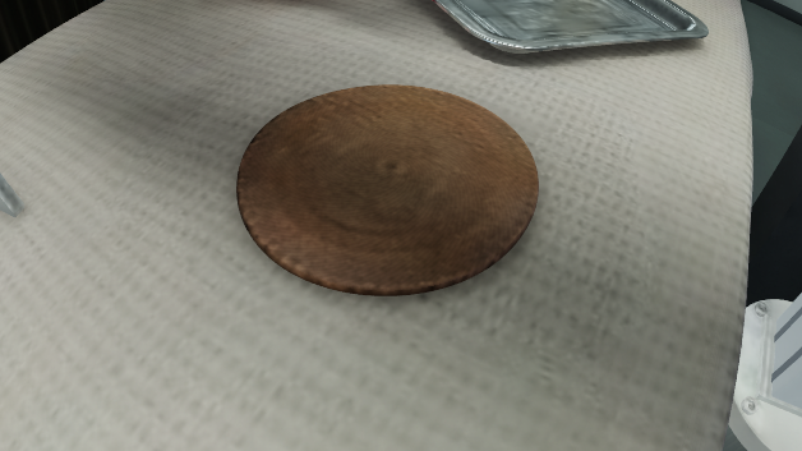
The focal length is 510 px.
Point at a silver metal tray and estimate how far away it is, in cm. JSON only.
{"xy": [554, 9], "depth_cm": 43.5}
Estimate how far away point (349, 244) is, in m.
0.218
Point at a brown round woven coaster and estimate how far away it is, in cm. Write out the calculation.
Location: (305, 173)
Opposite edges: (236, 190), (538, 190)
Size in pixels = 538 - 236 = 302 px
Physical size ~ 15.1 cm
Depth = focal length * physical size / size in pixels = 510 * 15.1 / 302 = 25.5 cm
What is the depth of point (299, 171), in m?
0.245
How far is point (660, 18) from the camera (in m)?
0.463
